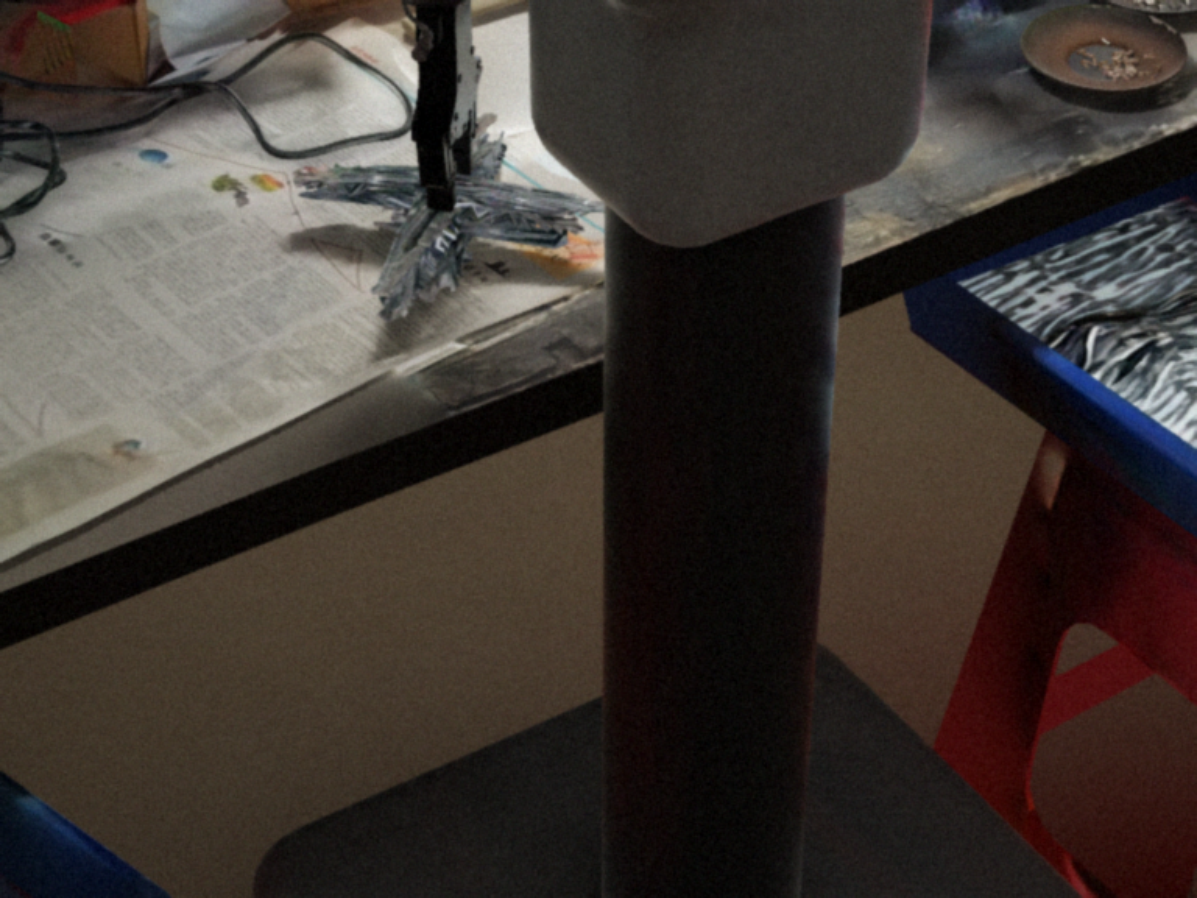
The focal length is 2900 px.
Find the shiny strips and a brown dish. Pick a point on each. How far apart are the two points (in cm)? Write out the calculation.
Shiny strips: pixel (1065, 279), depth ~ 206.1 cm
Brown dish: pixel (1060, 38), depth ~ 208.9 cm
Gap across the image ~ 17.6 cm
Depth gap = 208.9 - 206.1 = 2.8 cm
Distance = sqrt(gap across the image**2 + depth gap**2) = sqrt(17.6**2 + 2.8**2) = 17.8 cm
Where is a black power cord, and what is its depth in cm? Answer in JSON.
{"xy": [30, 201], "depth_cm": 191.2}
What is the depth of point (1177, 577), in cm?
196.8
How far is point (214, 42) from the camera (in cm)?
204.8
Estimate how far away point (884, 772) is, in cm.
202.8
